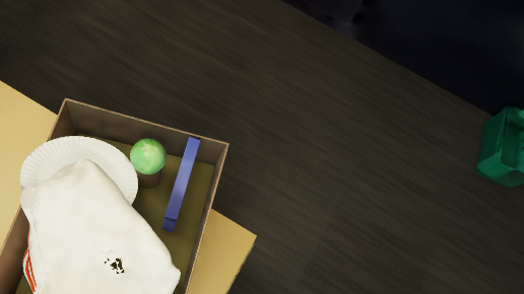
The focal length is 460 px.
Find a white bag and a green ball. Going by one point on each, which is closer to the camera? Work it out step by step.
White bag: pixel (63, 285), depth ≈ 84.8 cm
Green ball: pixel (152, 158), depth ≈ 97.9 cm
Depths: 84.8 < 97.9
Closer to the camera: white bag
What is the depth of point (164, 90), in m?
2.165
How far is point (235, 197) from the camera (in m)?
2.058
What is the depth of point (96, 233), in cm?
83.5
